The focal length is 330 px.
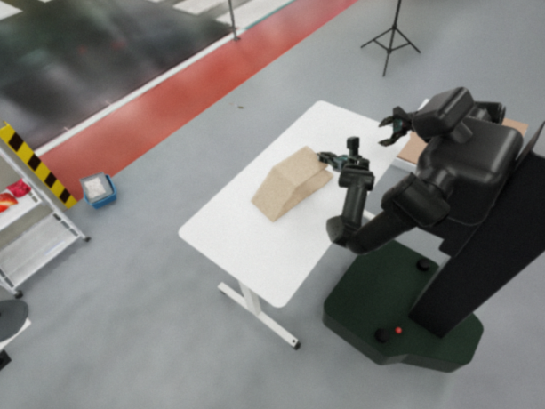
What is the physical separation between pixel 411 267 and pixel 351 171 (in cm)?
87.6

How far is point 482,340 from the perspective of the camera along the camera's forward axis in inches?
72.30

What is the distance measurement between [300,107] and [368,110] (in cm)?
65.9

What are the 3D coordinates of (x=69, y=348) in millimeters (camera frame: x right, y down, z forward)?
(-1220, 864, 1996)

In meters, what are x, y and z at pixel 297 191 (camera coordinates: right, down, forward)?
(0.120, -0.062, 1.572)

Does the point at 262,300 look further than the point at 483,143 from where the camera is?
Yes

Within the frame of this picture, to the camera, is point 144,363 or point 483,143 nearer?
point 483,143

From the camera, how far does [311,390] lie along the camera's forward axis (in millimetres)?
1756

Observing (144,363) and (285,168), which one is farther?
(144,363)

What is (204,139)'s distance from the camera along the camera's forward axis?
3085 mm

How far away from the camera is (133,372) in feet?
6.172

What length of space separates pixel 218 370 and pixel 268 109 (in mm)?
2381

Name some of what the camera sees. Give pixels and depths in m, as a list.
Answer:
- brown towel [291, 188]: 1.418 m
- rack [0, 220]: 2.036 m
- blue bin [104, 187]: 2.690 m
- snack bag [5, 202]: 2.073 m

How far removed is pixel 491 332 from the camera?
1.858 m

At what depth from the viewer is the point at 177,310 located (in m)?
2.084

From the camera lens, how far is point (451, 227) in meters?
1.040

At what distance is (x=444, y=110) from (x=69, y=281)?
245.3 cm

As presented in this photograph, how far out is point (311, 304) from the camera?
80.33 inches
